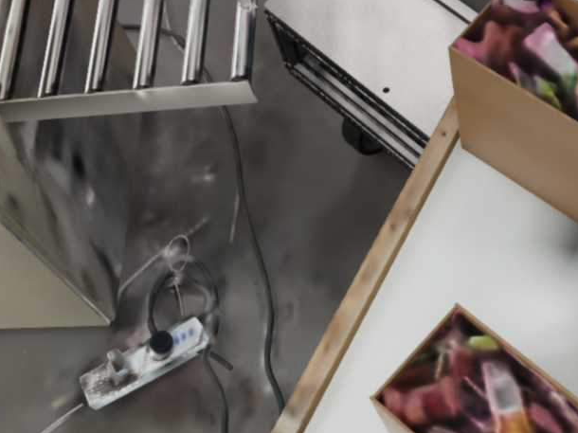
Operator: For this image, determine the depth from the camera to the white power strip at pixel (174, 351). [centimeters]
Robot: about 173 centimeters
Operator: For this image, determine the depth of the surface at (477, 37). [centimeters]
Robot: about 91 centimeters
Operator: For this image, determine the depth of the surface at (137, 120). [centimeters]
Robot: about 191 centimeters
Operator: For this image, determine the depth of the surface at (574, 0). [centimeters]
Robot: about 89 centimeters
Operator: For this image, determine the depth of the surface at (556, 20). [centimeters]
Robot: about 90 centimeters
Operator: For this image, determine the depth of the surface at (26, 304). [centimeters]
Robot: about 167 centimeters
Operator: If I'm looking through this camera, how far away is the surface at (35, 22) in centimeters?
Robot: about 151 centimeters
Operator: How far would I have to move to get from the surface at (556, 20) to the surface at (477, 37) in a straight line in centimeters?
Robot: about 7 centimeters
